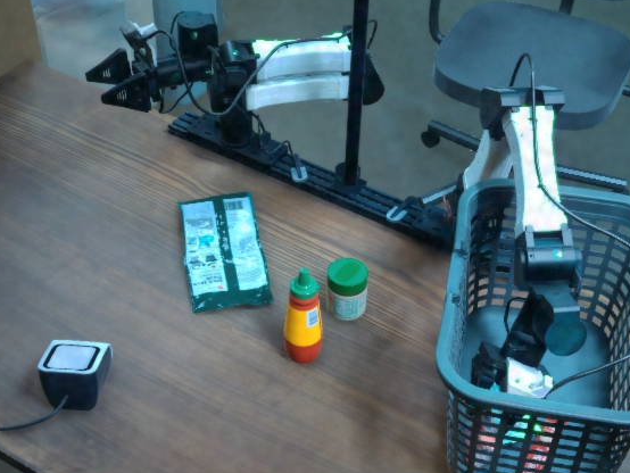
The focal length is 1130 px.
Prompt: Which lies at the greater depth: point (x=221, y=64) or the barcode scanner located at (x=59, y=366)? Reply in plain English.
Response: Point (x=221, y=64).

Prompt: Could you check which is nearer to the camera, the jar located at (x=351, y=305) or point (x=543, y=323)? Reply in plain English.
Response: I'd say point (x=543, y=323).

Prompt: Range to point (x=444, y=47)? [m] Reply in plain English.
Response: About 2.96 m from the camera.

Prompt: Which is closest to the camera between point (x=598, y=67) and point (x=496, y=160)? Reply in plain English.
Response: Point (x=496, y=160), by the look of it.

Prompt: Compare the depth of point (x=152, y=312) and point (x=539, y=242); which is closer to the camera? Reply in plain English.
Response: It's point (x=539, y=242).

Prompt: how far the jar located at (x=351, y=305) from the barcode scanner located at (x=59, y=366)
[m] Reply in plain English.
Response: My estimate is 0.47 m.

